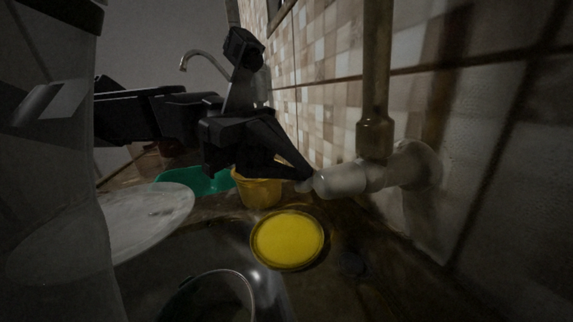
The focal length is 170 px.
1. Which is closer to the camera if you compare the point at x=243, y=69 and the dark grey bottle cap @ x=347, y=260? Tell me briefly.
Looks like the point at x=243, y=69.
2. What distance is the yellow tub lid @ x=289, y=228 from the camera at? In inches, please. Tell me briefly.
Around 11.4 in.
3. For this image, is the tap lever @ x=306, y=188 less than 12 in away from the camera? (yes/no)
Yes.
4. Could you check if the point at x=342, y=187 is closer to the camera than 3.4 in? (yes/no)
No.
